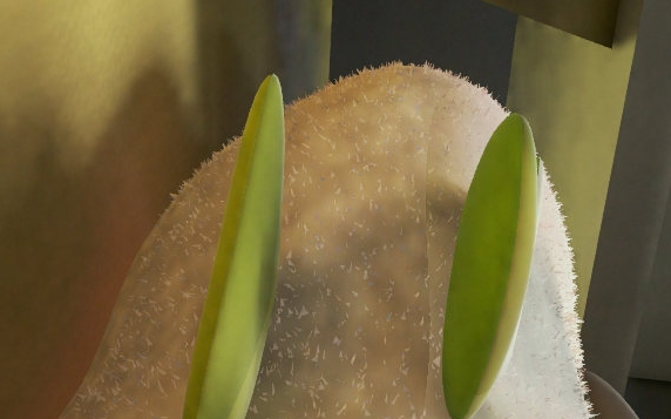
Can you tell how far the spot at pixel x=379, y=371 is from the camera? I'd estimate 13.5cm.
Does the camera see the spot at pixel x=12, y=410 at a greater distance than the spot at pixel x=298, y=24? Write 1 for yes and 0 for no. 0
Does the spot at pixel x=14, y=171 or the spot at pixel x=465, y=86 sit farther from the camera? It would be the spot at pixel x=465, y=86.
What distance separates the spot at pixel x=465, y=86 from the spot at pixel x=379, y=371? Roughly 8.6cm in a straight line.
